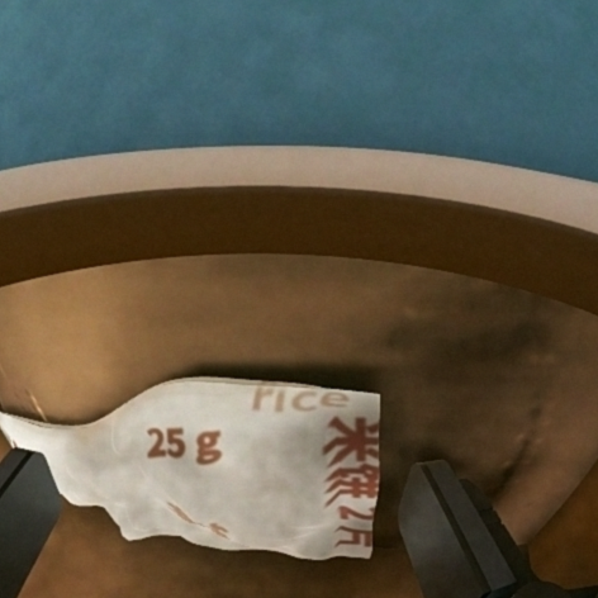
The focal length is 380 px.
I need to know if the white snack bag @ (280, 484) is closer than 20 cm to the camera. yes
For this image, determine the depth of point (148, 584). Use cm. It's 9.2 cm away.
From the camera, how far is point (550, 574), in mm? The depth is 81 mm.
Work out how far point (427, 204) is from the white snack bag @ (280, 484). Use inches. Around 2.5 in.
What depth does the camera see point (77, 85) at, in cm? It's 6.8 cm away.
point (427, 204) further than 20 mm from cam yes
